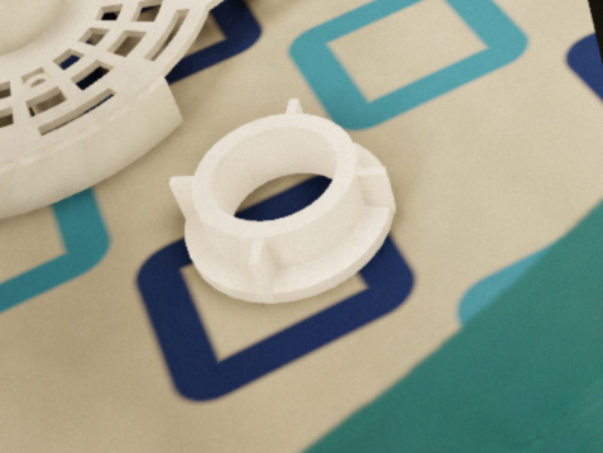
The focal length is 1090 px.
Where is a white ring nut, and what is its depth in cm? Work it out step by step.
Location: (235, 267)
Opposite edges: (191, 258), (376, 158)
Span in pixels = sqrt((376 - 191)^2 + (258 - 158)^2) = 210 px
Actual span: about 4.4 cm
Depth = focal length * actual span / span in pixels = 1090 * 4.4 / 210 = 22.8 cm
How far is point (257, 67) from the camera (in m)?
0.27
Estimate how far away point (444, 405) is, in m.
0.19
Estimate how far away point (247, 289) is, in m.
0.21
